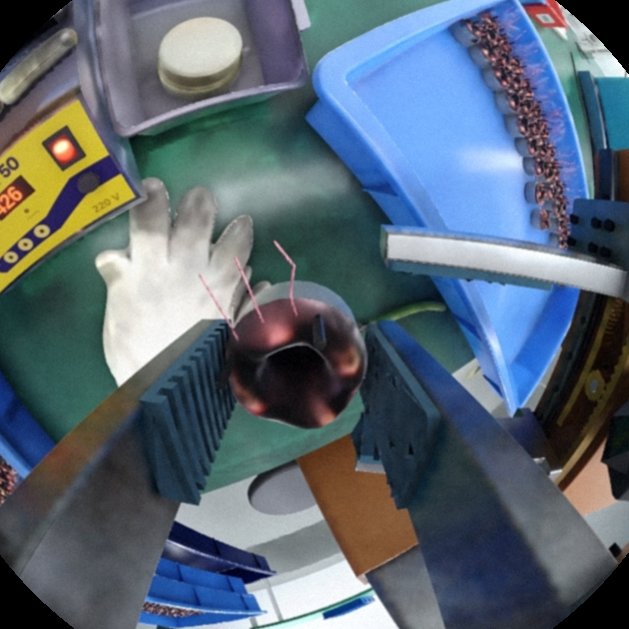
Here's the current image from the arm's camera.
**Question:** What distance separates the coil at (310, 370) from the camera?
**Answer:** 0.076 m

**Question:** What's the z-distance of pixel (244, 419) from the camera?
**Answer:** 0.249 m

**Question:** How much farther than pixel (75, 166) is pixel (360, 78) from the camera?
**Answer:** 0.082 m

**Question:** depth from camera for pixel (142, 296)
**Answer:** 0.164 m

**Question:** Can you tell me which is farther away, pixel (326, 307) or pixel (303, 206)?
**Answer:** Pixel (303, 206)

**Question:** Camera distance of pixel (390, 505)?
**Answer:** 0.264 m

